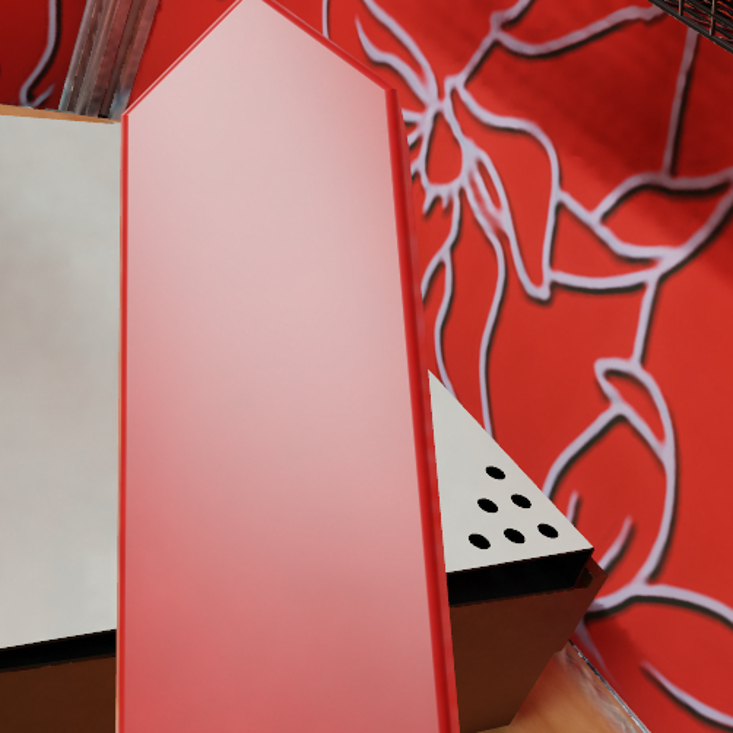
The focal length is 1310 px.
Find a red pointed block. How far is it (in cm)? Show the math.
Pixel: (224, 622)
Edges: (118, 420), (431, 420)
Span in pixels = 431 − 118 = 313 px
Real span ≈ 2.4 cm
Distance from the camera = focal length × real span / span in pixels = 1310 × 2.4 / 313 = 10.0 cm
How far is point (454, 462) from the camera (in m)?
0.47
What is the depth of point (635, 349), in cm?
56.5
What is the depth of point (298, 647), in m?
0.09
